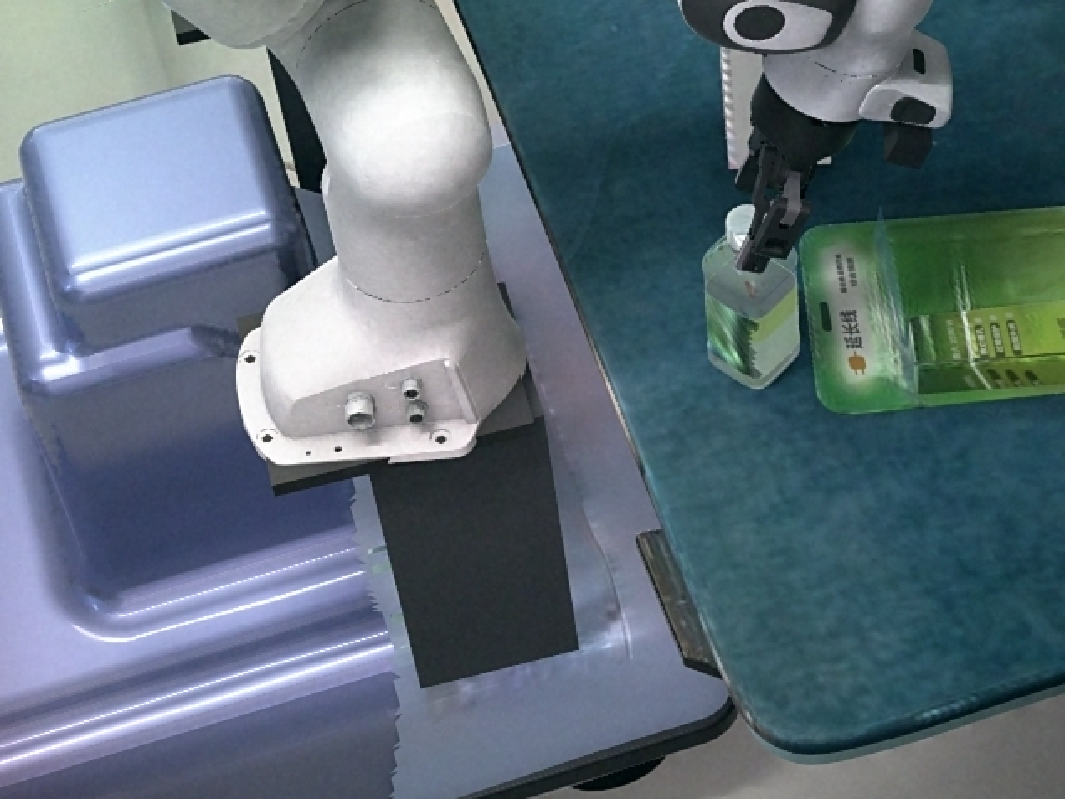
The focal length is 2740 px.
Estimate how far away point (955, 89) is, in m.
2.27
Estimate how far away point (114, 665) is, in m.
2.40
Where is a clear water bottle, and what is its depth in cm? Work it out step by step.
Position in the image: (766, 349)
Endpoints: (706, 312), (798, 309)
Apparent size = √((798 − 706)² + (312 − 309)²) = 92 px
True size ≈ 6.9 cm
Depth = focal length × true size ÷ apparent size = 2740 × 6.9 ÷ 92 = 205.5 cm
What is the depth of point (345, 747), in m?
2.40
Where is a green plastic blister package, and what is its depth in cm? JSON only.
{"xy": [923, 270], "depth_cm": 210.3}
